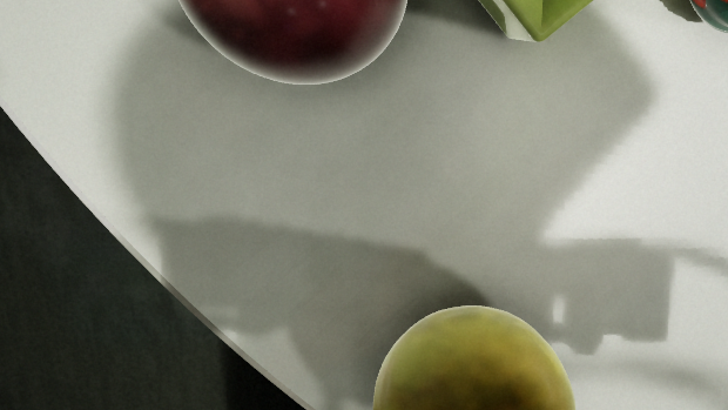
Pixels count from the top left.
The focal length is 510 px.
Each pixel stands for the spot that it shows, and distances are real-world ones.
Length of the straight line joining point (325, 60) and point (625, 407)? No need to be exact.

15 centimetres

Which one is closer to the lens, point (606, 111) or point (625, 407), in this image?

Point (606, 111)

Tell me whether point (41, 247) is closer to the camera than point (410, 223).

No

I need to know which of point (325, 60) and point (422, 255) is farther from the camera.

Point (422, 255)

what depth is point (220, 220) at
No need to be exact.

17 centimetres

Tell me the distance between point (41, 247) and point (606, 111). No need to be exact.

115 centimetres

